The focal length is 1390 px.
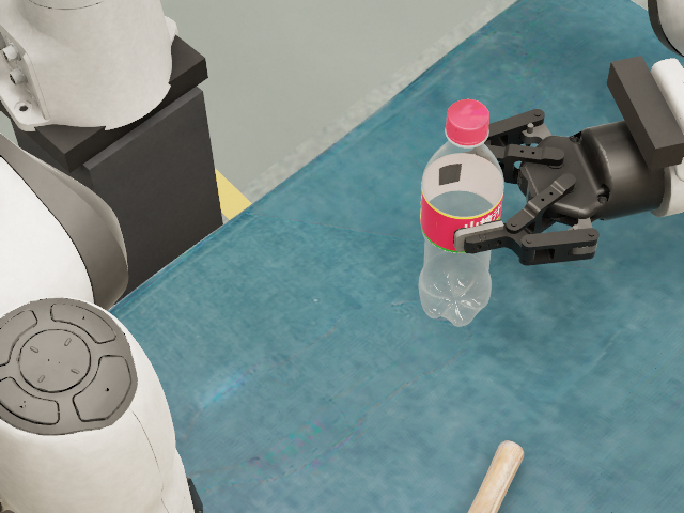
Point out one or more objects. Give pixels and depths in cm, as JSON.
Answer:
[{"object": "clear plastic bottle", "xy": [454, 168], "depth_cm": 102.3}]

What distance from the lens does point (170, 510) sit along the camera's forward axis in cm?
70.5

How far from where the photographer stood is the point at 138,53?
1262 millimetres

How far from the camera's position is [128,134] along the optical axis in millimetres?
1318

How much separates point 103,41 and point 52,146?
0.120m

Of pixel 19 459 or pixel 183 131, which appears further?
pixel 183 131

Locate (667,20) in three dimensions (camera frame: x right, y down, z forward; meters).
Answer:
(0.265, -0.192, 1.129)

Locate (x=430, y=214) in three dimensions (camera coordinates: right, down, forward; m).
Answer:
(0.068, -0.032, 1.061)

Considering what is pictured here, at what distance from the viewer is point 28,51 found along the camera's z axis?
123.3 cm

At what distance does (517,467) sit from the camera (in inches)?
42.53

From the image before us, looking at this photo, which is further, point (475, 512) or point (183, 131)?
point (183, 131)

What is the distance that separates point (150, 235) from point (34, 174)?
2.358 ft

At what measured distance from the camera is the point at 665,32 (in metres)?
1.144

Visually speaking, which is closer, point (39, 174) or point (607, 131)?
point (39, 174)

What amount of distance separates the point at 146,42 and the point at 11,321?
2.234 ft

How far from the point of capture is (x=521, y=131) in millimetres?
1116

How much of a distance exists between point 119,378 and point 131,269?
32.79 inches

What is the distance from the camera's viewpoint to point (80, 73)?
4.085 feet
